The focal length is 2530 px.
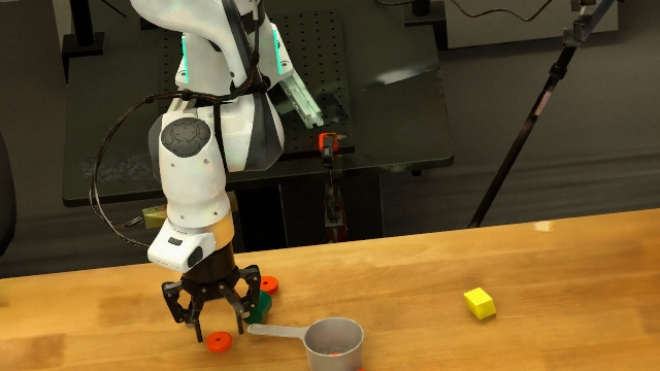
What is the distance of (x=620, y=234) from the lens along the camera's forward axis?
3.768 meters

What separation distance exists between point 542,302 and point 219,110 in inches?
21.86

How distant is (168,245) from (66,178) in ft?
1.624

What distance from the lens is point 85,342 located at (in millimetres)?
3665

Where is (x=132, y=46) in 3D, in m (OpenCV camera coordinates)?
(-0.329, -0.231, 4.210)

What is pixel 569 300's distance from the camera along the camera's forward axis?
143.75 inches

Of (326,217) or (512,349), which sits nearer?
(512,349)

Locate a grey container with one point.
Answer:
(318, 343)

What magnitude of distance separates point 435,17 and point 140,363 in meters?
0.895

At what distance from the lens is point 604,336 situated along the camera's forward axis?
357.9cm

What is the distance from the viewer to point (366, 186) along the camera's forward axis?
195.99 inches

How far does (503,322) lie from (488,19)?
74.17 inches

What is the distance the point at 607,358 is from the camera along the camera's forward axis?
3540mm

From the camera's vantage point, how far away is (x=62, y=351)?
11.980 feet

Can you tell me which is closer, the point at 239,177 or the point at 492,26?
the point at 239,177

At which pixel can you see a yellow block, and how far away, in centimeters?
(476, 305), 361.3 centimeters

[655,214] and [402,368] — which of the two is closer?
[402,368]

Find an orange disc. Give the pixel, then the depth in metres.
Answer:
(218, 344), 3.619 metres

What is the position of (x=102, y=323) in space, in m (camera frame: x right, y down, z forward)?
(-0.332, 0.201, 3.698)

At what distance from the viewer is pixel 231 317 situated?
368.3 centimetres
